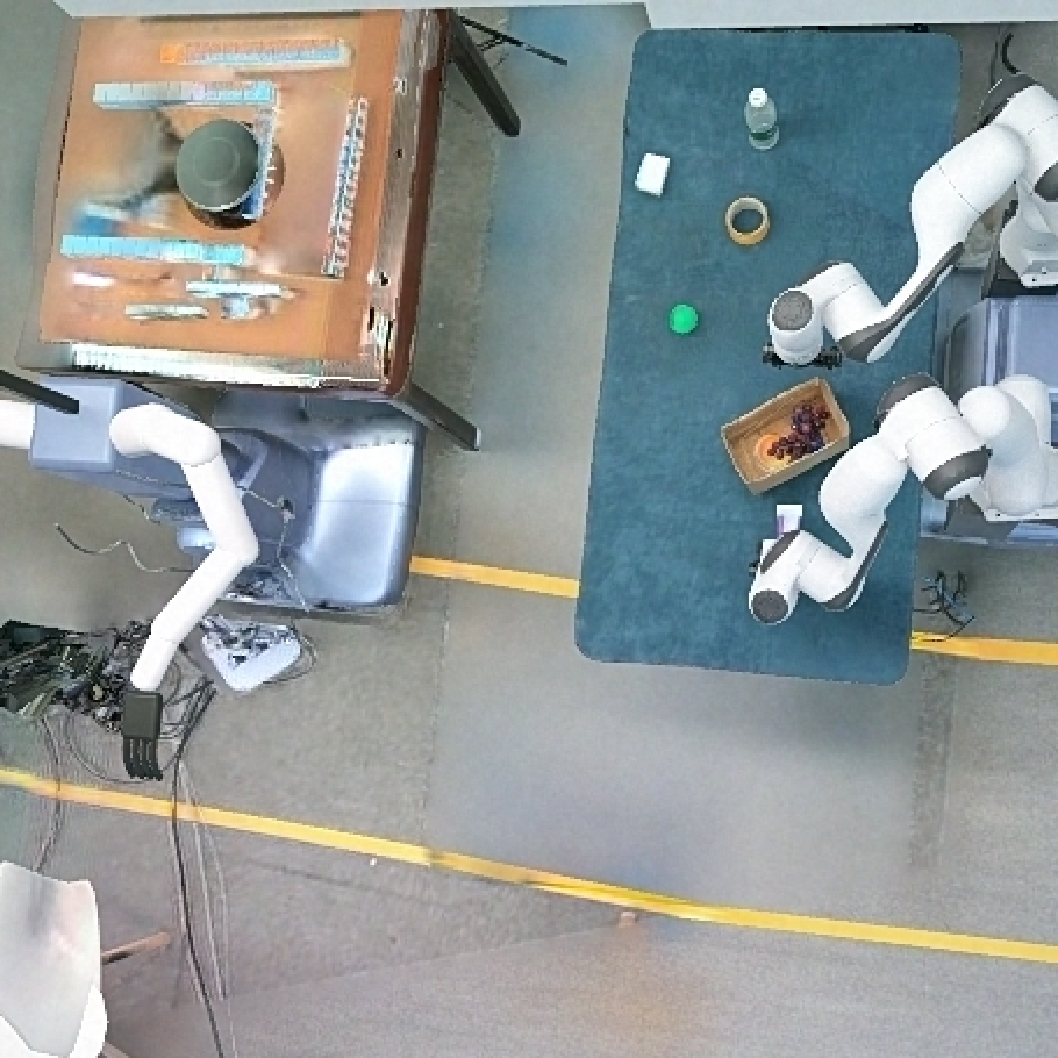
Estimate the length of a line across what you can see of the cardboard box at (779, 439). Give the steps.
Actual size ≈ 24.7 cm
Edges: (734, 463), (839, 408)
Size in pixels = √((839 - 734)² + (463 - 408)²) = 119 px
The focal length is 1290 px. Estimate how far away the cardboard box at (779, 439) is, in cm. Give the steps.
Depth = focal length × actual size / size in pixels = 1290 × 24.7 / 119 = 267.8 cm
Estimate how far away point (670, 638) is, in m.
2.791
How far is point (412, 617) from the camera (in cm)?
369.4
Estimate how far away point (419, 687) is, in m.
3.673
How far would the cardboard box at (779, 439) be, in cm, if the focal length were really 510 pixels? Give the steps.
Depth = focal length × actual size / size in pixels = 510 × 24.7 / 119 = 105.9 cm
